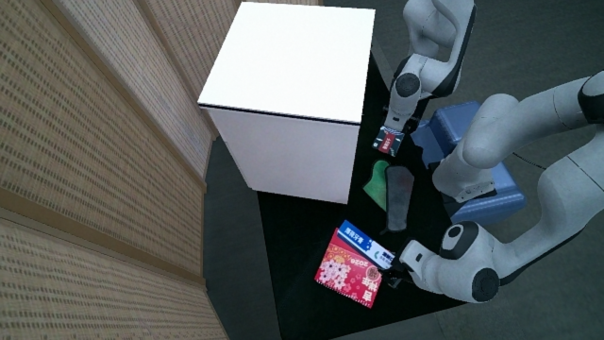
Prompt: Which of the white cabinet @ (277, 75) and the blue toothpaste box @ (359, 241) is the camera farther from?
Response: The blue toothpaste box.

Prompt: Which of the spot at pixel (301, 321) and the cloth @ (394, 189) is the camera farther from?
Response: The cloth @ (394, 189).

Prompt: Which of the spot at pixel (26, 129) and the spot at pixel (91, 124) is the camera farther from?
Response: The spot at pixel (91, 124).

Prompt: What's the range from the camera to the spot at pixel (64, 134)? No need to be exact.
Response: ~90 centimeters.

Prompt: The spot at pixel (423, 58) closer than 52 centimeters to the lens?
Response: No.

Prompt: From where this photo was taken, how far away is the spot at pixel (492, 101)? No need to be exact.
Response: ~91 centimeters.

Prompt: From this vantage point, how far off is the spot at pixel (347, 160)? No need to be exact.
Response: ~87 centimeters.

